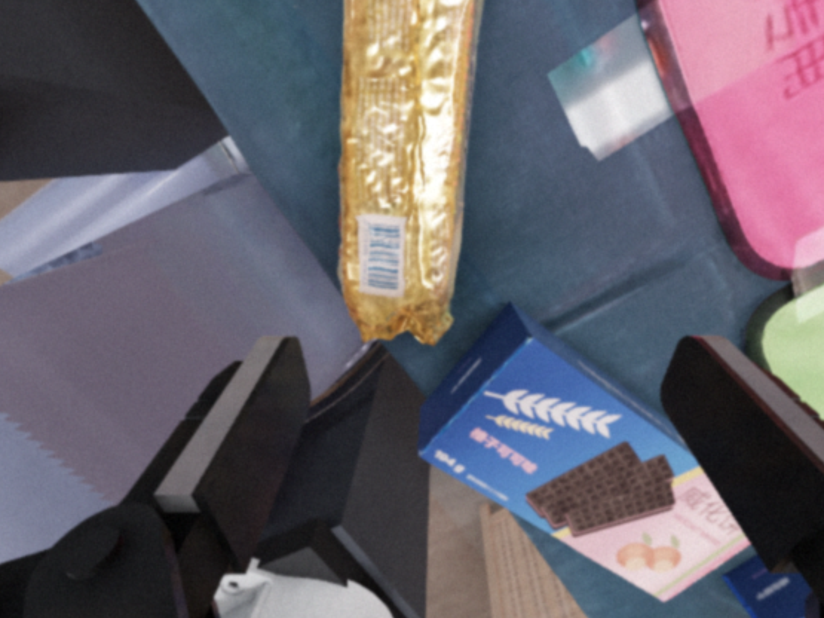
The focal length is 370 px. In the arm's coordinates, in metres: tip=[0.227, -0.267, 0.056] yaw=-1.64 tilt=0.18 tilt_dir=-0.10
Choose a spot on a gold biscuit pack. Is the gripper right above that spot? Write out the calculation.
Gold biscuit pack: at (423, 79)
Where the gripper would land: (459, 242)
Gap right in the picture ≈ -0.017 m
Gap up in the picture ≈ 0.072 m
Picture right, in the arm's axes = (cos(yaw), sin(yaw)) = (cos(-1.64), sin(-1.64)) = (-0.069, -0.998)
Picture up, in the arm's axes = (-sin(yaw), cos(yaw)) = (0.998, -0.069)
Move = gap right × picture right + gap up × picture up = -0.017 × (-0.069, -0.998) + 0.072 × (0.998, -0.069) = (0.073, 0.012) m
New position = tip + move = (0.227, -0.267) + (0.073, 0.012) = (0.300, -0.255) m
Length of the move = √(0.073² + 0.012²) = 0.074 m
Lined up (within 0.02 m)? 0.074 ≥ 0.02, so no
